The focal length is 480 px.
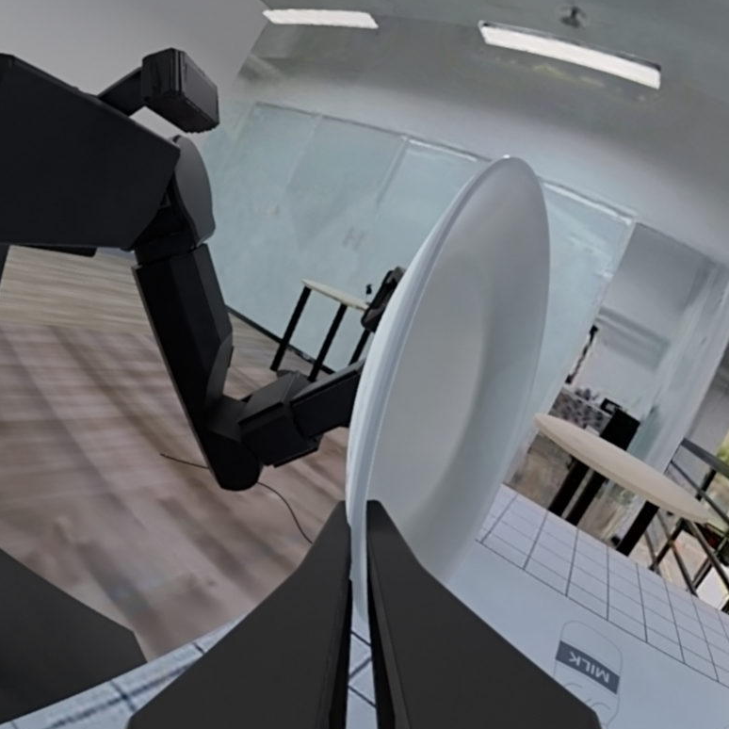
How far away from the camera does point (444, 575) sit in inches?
6.84

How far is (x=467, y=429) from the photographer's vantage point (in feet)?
0.658

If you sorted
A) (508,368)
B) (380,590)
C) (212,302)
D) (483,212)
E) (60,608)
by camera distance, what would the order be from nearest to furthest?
(380,590), (483,212), (508,368), (212,302), (60,608)

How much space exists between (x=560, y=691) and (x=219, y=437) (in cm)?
60.7

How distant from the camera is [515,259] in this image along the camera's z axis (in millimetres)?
176

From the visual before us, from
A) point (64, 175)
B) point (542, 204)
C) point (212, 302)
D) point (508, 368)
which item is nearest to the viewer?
point (542, 204)

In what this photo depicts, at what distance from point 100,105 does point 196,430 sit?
1.423 ft

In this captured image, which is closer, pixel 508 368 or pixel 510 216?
pixel 510 216

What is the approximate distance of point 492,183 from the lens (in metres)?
0.116

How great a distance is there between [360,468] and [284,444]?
52.8 cm

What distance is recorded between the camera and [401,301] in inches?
3.45

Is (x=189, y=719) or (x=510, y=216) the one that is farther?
(x=510, y=216)

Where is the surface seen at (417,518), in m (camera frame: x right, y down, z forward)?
(0.020, 0.058, 0.173)

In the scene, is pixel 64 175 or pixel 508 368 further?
pixel 64 175

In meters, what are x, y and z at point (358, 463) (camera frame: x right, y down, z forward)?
(-0.001, 0.018, 0.086)

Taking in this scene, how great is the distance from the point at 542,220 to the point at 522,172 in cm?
4.1

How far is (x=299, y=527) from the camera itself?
1.856m

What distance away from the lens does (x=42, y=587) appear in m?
0.722

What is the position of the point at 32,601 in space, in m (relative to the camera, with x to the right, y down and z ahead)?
(-0.635, 0.454, 0.677)

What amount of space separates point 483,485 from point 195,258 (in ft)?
1.428

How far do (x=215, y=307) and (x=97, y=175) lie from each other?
25.6cm

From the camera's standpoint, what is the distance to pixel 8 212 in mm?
236

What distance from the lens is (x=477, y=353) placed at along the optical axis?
0.620 feet
